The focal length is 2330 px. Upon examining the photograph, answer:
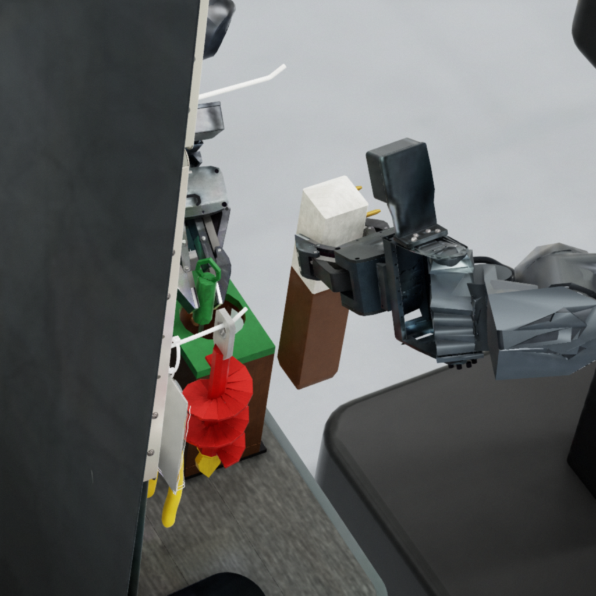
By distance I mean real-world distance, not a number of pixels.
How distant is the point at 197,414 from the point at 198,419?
0.057 metres

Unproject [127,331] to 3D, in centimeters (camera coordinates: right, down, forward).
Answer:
(-12.9, 2.5, 176.4)

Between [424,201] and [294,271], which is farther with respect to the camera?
[294,271]

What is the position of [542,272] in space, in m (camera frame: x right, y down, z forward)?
(0.201, -0.021, 1.913)

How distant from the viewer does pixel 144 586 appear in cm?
230.1

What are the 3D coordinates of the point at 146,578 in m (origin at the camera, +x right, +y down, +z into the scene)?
(-0.150, 0.278, 2.308)

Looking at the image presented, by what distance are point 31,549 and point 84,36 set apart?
63.7cm

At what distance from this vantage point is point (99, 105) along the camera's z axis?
1673 millimetres

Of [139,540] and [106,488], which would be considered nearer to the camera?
[106,488]

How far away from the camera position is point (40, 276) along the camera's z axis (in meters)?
1.893

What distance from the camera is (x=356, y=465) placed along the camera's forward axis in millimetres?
3096

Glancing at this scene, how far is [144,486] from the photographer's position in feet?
6.750

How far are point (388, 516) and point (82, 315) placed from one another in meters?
1.271

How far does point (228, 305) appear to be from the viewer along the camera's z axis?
235.9 centimetres

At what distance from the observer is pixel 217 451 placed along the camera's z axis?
211.8 centimetres

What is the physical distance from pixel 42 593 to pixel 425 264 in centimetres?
47.5

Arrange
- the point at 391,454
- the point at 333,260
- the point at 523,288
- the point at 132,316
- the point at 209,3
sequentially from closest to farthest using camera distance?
the point at 132,316 → the point at 523,288 → the point at 333,260 → the point at 209,3 → the point at 391,454

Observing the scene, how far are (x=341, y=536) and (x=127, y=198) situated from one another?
0.774m

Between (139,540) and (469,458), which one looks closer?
(139,540)

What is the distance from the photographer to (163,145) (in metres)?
1.597

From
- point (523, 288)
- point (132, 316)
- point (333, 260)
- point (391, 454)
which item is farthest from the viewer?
point (391, 454)

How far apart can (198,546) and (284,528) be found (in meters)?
0.093

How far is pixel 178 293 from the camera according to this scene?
2264 millimetres
